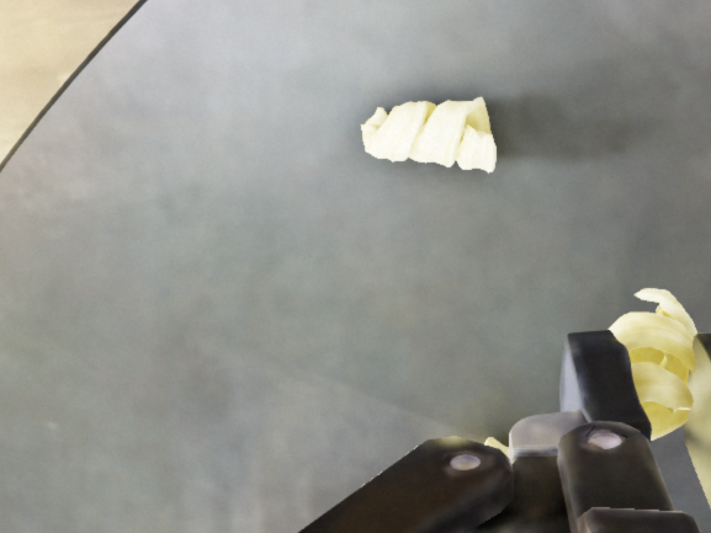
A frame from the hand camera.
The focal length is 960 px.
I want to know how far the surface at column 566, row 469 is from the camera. Somewhere near 11.4 cm.
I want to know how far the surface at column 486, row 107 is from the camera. Somewhere near 24.9 cm.
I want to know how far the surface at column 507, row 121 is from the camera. Somewhere near 24.9 cm.
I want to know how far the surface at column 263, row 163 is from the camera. Somewhere near 26.2 cm.
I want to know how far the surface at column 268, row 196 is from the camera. Somewhere near 26.4 cm.
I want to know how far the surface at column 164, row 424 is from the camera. Somewhere near 29.2 cm.
